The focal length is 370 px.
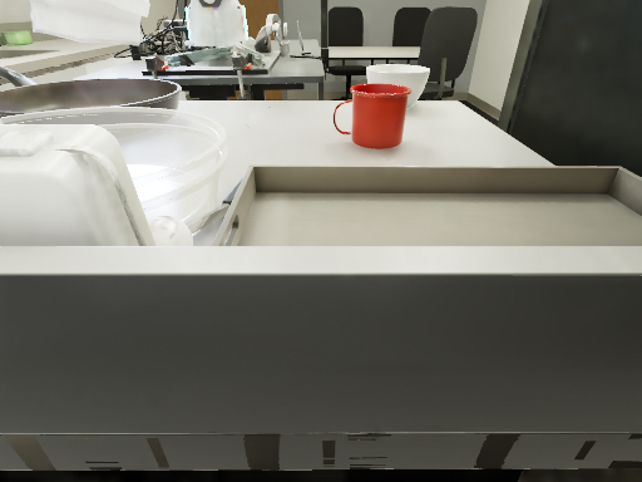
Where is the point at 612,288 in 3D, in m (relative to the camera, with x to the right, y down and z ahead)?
(0.109, 0.018, 0.139)

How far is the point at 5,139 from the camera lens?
167mm

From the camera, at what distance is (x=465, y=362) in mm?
160

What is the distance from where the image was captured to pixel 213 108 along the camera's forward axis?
0.79 metres

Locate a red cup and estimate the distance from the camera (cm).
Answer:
[370,108], 53.3 cm

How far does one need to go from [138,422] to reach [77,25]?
596 millimetres

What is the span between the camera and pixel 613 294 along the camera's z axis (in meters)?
0.14

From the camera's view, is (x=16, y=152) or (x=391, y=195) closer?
(x=16, y=152)

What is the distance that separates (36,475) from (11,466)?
1.333ft

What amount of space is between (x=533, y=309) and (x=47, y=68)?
2068 mm

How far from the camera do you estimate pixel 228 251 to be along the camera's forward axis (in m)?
0.15

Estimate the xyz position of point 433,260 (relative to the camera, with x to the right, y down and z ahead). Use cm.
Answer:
(4.3, 0.7, 14.2)

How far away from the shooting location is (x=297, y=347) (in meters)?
0.15

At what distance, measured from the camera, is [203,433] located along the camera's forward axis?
188mm

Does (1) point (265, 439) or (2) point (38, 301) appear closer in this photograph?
(2) point (38, 301)

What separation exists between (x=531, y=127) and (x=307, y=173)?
0.52 meters

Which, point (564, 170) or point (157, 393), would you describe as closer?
point (157, 393)

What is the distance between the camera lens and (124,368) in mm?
161
